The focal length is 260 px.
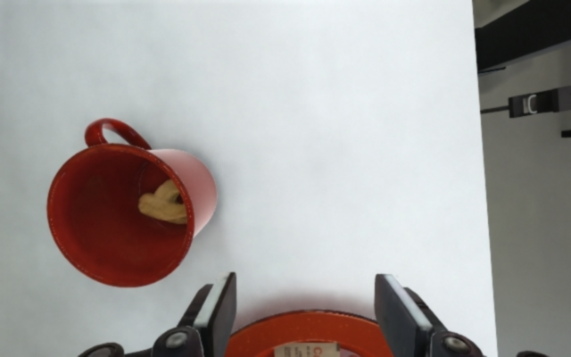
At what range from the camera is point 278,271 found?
0.243m

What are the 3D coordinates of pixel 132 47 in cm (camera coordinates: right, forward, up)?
(-12.9, 21.5, 11.0)

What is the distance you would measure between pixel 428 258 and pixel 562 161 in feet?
4.472

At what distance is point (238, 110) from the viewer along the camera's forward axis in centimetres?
22.1

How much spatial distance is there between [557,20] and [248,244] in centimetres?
45.4

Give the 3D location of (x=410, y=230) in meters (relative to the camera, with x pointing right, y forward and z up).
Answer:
(0.114, 0.233, -0.047)

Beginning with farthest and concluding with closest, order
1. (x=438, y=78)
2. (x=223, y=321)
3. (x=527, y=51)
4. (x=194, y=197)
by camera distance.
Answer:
1. (x=527, y=51)
2. (x=438, y=78)
3. (x=194, y=197)
4. (x=223, y=321)

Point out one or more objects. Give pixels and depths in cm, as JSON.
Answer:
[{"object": "red cup", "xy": [105, 255], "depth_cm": 17.6}]

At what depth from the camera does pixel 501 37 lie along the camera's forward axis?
39.2 centimetres

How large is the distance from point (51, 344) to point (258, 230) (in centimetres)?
24.9

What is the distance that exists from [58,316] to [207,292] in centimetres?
26.7

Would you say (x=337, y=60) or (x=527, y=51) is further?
(x=527, y=51)

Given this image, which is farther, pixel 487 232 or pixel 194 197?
pixel 487 232

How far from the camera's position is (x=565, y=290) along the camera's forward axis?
118.1 cm

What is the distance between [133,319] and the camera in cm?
25.6

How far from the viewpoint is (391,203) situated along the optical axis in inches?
9.02

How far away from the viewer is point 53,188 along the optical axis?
153mm

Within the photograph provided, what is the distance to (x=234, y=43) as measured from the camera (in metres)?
0.212
